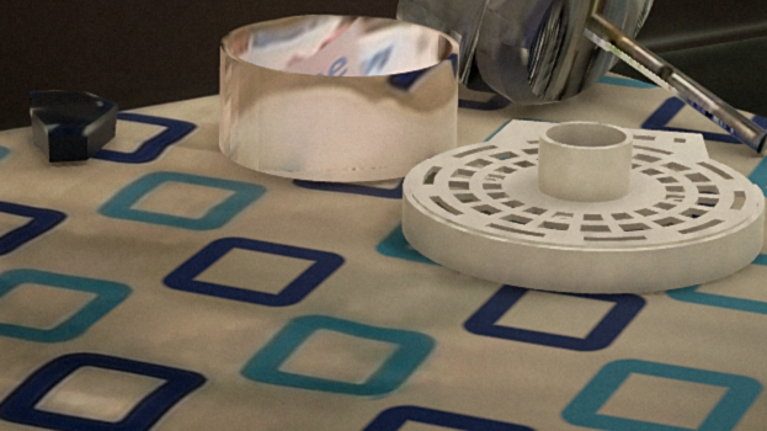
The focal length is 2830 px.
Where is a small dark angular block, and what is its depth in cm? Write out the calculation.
Location: (64, 115)
Edges: (32, 126), (115, 126)
Size in pixels = 115 - 32 = 83 px
Physical size ≈ 2.8 cm
Distance from the camera = focal length · physical size / size in pixels = 2830 · 2.8 / 83 = 95.5 cm
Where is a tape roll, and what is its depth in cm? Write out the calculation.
Location: (367, 121)
Edges: (220, 95), (457, 100)
Size in pixels = √((457 - 220)² + (100 - 95)²) = 237 px
Physical size ≈ 7.9 cm
Distance from the camera = focal length · physical size / size in pixels = 2830 · 7.9 / 237 = 94.3 cm
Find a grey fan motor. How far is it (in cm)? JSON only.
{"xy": [533, 31], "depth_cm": 98.0}
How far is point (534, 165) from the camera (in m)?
0.899
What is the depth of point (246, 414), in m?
0.732
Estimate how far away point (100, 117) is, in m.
0.940
